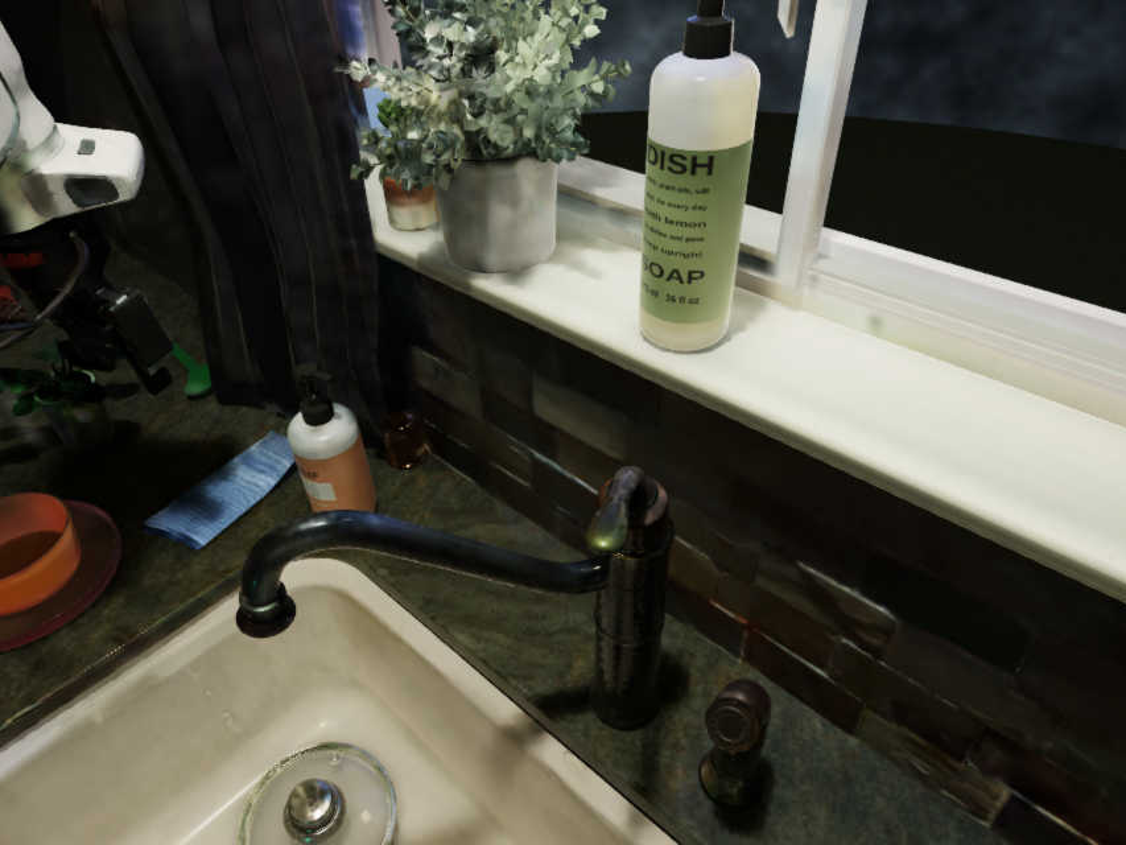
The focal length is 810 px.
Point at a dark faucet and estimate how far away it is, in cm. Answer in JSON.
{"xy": [619, 523], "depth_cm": 40.4}
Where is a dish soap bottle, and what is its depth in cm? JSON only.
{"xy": [685, 112], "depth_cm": 44.3}
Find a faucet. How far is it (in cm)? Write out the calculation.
Location: (643, 618)
Edges: (594, 619), (663, 625)
Span in the image = sqrt((663 - 594)**2 + (625 - 619)**2) = 69 px
Physical span ~ 4.9 cm
Depth = focal length * physical span / span in the image = 810 * 4.9 / 69 = 57.5 cm
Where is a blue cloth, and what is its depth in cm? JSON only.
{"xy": [240, 485], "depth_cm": 85.7}
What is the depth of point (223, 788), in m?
0.820
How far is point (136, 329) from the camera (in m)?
0.614
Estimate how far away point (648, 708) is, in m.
0.621
